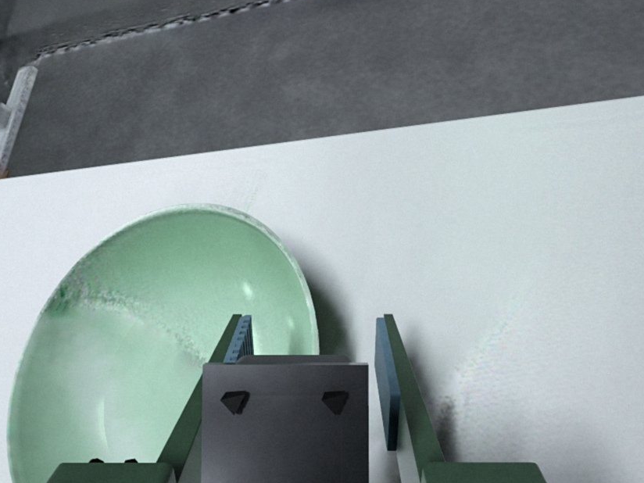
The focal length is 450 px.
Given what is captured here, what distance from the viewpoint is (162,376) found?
0.26m

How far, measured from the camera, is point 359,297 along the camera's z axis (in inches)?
9.55

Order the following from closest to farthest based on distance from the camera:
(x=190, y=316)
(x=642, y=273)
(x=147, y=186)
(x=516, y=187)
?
(x=642, y=273) → (x=516, y=187) → (x=190, y=316) → (x=147, y=186)

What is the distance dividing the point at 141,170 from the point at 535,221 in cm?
26.3

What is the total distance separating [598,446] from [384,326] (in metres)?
0.11

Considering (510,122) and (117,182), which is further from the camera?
(117,182)

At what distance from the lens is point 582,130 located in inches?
9.22

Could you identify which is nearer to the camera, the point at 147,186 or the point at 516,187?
the point at 516,187

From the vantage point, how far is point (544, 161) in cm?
23.5

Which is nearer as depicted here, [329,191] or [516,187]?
[516,187]

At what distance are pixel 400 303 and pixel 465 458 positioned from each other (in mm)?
78

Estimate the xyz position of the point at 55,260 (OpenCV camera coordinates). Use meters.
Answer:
(-0.192, 0.014, 0.325)

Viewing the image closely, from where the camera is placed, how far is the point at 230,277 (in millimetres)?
250

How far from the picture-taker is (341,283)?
0.816ft

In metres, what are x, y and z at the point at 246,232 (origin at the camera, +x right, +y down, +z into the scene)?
(-0.037, -0.004, 0.220)

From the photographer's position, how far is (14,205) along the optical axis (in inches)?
14.16

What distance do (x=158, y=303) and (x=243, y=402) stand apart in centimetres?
20.6

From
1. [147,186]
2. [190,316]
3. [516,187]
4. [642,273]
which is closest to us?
[642,273]

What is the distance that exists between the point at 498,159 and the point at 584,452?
0.15m

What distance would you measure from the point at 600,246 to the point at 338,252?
132 mm

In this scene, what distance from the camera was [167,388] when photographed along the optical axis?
0.25 metres

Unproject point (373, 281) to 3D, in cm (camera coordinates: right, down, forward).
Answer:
(2.8, 2.2, 24.3)

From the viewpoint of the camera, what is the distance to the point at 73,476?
95mm
